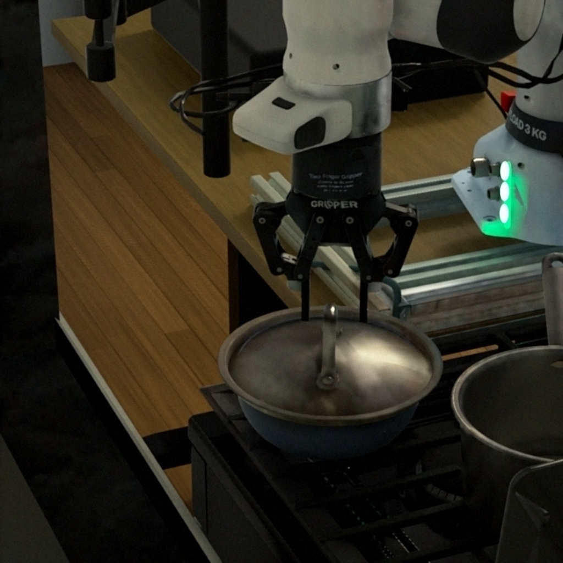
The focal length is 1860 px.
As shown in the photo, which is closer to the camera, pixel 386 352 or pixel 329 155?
pixel 329 155

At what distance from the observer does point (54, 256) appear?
5.997ft

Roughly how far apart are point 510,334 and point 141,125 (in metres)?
0.875

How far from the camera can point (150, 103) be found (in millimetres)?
2612

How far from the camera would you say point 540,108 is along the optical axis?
2.022 metres

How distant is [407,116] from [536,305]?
22.86 inches

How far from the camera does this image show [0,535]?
233.6cm

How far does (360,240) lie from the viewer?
155.6cm

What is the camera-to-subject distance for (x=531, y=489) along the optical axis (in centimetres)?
114.0

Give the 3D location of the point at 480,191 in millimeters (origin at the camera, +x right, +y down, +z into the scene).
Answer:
(232, -105, 2173)

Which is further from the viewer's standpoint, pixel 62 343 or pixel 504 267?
pixel 504 267

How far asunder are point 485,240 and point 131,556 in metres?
0.804

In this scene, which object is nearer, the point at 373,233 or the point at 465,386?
the point at 465,386

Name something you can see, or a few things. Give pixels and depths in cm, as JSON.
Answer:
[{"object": "black stove", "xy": [316, 521], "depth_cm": 153.4}, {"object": "steel pan lid", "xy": [288, 373], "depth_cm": 159.1}]

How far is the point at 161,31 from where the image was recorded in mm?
2830

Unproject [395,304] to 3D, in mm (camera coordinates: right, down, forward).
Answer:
(121, 25, 1990)

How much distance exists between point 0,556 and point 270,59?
73.8 cm

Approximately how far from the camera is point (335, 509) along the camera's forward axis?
5.301 ft
